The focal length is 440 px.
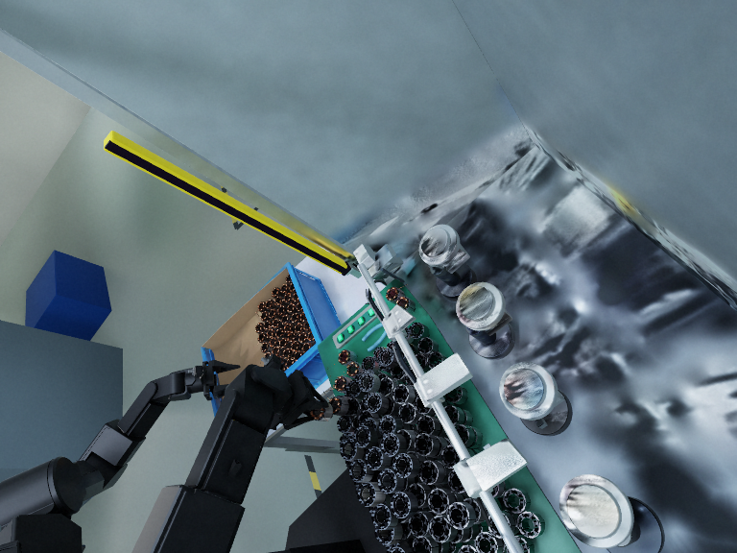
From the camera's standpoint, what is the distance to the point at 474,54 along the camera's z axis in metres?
0.774

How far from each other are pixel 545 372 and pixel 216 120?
632 mm

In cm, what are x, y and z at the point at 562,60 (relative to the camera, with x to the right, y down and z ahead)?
(22.7, -25.2, 51.4)

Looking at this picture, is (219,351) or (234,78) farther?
(219,351)

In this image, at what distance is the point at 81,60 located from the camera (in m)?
0.571

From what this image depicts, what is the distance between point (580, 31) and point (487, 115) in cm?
46.0

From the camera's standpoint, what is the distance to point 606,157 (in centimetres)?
64.3

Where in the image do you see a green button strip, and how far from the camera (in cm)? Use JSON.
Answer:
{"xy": [368, 319], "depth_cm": 107.5}

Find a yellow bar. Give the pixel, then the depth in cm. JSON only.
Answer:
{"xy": [239, 212], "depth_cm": 80.5}

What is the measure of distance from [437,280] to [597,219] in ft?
1.110

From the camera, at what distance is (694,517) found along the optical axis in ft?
2.024

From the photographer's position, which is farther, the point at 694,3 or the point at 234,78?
the point at 234,78

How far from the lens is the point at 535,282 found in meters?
0.876

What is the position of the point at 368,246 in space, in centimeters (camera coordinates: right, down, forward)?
(0.1, -6.9, 100.7)

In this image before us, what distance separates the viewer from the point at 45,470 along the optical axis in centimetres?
87.5

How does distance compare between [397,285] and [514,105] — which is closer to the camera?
[514,105]

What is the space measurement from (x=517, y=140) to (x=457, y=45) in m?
0.287

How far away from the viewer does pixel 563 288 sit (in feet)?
2.753

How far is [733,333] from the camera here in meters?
0.663
